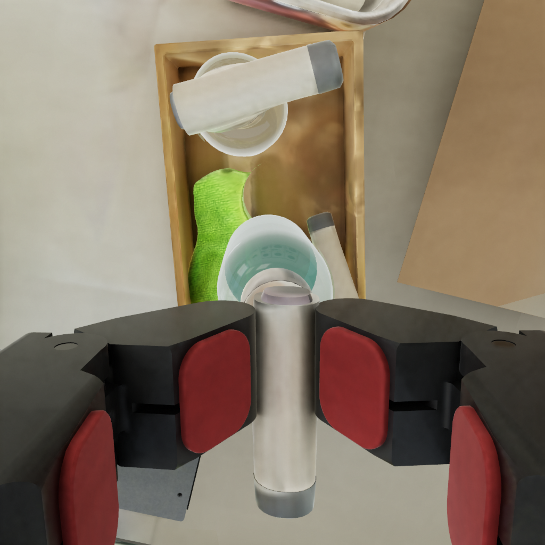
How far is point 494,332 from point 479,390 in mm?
41

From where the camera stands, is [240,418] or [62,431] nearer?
[62,431]

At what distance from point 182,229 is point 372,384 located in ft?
1.03

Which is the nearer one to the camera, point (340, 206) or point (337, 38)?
point (337, 38)

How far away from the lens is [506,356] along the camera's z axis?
134 millimetres

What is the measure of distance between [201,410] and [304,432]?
0.05 m

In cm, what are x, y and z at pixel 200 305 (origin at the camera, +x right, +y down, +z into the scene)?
(-2.5, 1.1, 18.7)

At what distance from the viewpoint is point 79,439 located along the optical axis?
103mm

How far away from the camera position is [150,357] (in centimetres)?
14.9

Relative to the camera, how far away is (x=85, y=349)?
141 mm

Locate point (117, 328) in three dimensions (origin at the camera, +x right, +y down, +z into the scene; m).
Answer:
(-0.047, 0.017, 0.163)

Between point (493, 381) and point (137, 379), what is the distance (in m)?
0.09

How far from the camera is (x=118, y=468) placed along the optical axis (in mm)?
1073

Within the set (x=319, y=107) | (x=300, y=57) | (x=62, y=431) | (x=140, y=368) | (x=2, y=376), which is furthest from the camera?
(x=319, y=107)

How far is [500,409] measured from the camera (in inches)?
4.23

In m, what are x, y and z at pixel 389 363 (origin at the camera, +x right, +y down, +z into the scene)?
(0.033, 0.026, 0.152)

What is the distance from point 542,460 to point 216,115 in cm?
20.0

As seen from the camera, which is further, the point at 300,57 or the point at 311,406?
the point at 300,57

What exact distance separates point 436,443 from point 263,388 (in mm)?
59

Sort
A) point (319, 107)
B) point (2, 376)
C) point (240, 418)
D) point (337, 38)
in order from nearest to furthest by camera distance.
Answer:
point (2, 376)
point (240, 418)
point (337, 38)
point (319, 107)

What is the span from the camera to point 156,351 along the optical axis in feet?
0.49

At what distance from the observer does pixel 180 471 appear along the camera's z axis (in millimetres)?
1075

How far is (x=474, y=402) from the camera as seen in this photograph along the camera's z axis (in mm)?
114
